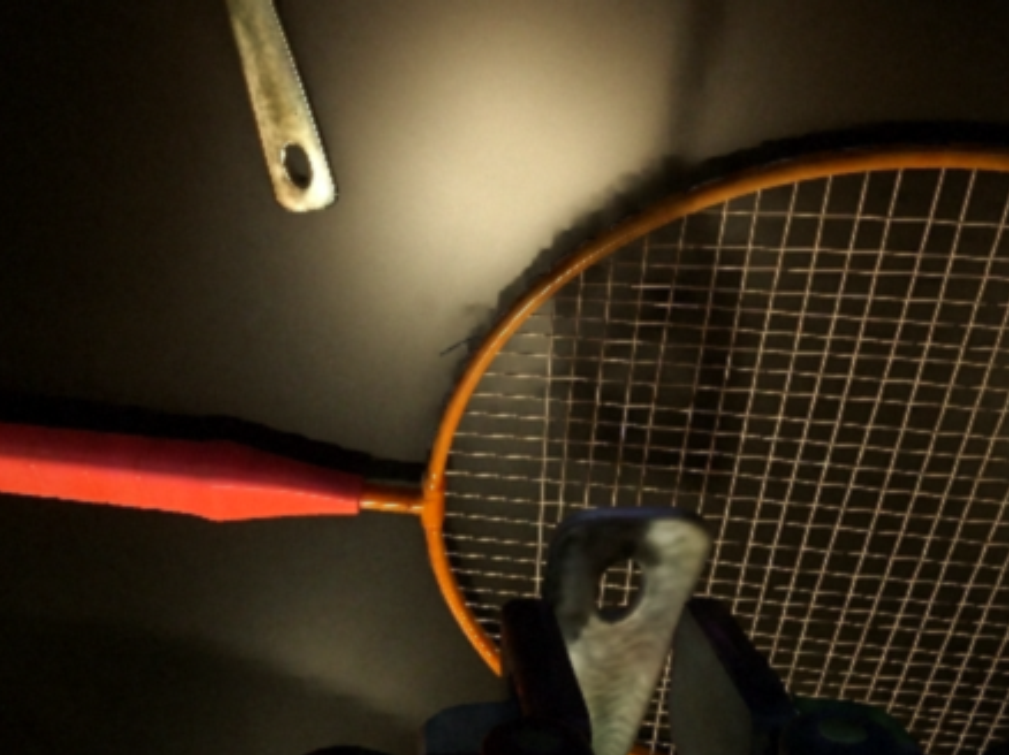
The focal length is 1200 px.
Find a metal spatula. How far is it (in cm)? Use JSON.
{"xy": [291, 104], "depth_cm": 34.5}
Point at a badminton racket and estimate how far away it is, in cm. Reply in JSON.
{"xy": [61, 468], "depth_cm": 42.7}
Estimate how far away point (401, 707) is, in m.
0.520
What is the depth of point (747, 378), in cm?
38.2
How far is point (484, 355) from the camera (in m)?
0.377
